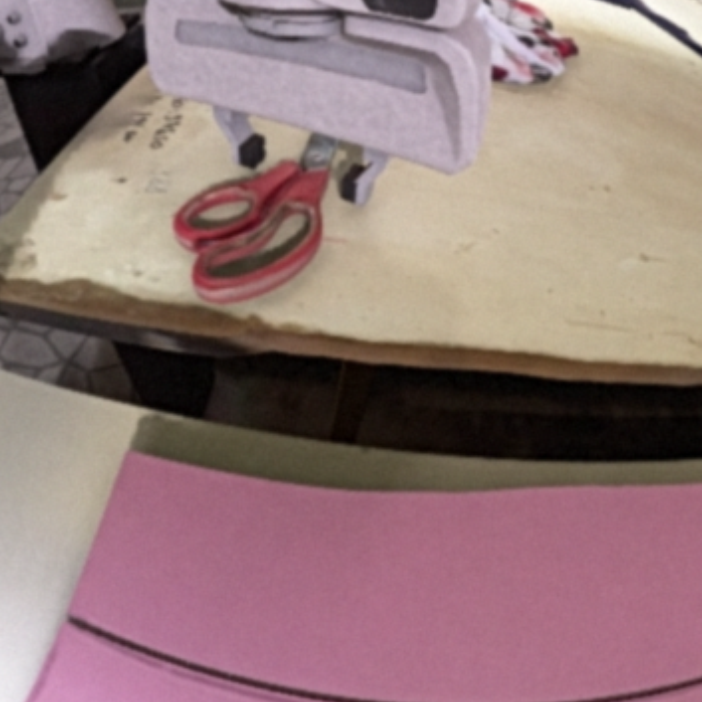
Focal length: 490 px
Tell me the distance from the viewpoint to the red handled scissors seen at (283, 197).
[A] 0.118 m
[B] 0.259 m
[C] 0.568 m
B
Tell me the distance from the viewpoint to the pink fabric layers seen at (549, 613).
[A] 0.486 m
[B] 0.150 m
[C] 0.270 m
B
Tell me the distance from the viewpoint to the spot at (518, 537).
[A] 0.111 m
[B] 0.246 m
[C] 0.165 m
C
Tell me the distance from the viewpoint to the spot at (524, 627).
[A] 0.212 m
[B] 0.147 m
B
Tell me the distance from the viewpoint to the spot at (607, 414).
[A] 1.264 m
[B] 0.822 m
A
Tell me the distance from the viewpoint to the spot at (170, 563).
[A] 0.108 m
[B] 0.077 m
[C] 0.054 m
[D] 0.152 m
D
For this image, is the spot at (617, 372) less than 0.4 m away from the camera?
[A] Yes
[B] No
A
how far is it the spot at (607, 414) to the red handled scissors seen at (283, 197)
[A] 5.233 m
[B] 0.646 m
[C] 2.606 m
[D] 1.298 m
D
